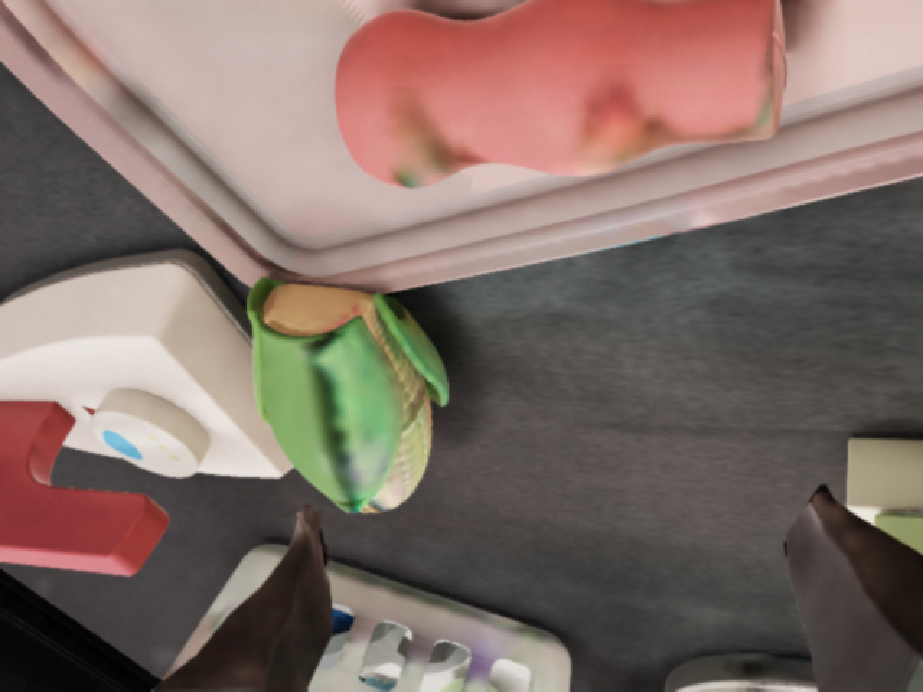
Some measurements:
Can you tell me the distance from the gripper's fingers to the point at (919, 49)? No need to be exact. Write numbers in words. four inches
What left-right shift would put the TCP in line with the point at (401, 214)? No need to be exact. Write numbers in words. one inch left
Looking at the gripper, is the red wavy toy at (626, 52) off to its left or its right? right
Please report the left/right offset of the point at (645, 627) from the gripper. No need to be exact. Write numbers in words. two inches right
